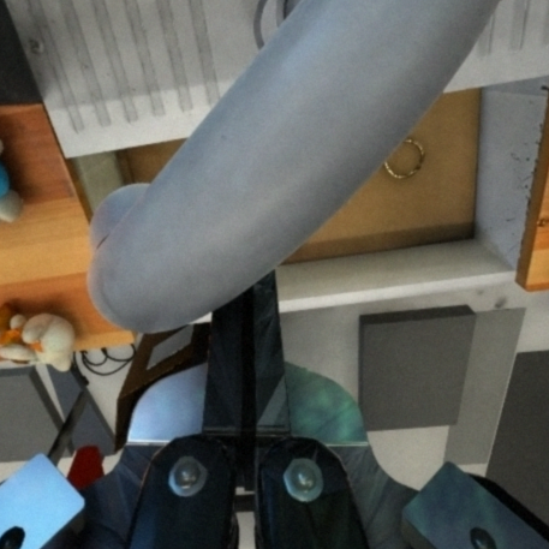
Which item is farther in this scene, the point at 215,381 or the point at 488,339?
the point at 488,339

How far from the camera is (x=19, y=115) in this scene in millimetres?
223

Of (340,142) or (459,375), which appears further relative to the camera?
(459,375)

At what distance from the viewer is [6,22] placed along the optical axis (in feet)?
0.64

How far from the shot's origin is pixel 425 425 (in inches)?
47.53

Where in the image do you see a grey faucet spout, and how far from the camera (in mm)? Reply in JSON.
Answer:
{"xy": [190, 243], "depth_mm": 41}

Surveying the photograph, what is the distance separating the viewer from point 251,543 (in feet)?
5.28

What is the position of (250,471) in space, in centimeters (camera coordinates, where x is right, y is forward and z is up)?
(-0.4, 6.2, -3.2)

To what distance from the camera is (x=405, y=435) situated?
1.30 m

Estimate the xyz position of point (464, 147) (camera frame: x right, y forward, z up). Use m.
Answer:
(0.169, 0.343, 0.116)

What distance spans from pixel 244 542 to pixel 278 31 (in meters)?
1.94

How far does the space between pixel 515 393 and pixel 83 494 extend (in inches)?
56.27

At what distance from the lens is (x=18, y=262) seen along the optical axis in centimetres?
27.5

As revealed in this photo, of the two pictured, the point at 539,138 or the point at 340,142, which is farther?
the point at 539,138

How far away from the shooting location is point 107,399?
115.8 cm

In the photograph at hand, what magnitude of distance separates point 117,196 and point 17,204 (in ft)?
0.58

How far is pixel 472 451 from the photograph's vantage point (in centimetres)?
135.2

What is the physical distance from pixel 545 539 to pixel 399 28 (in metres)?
0.06
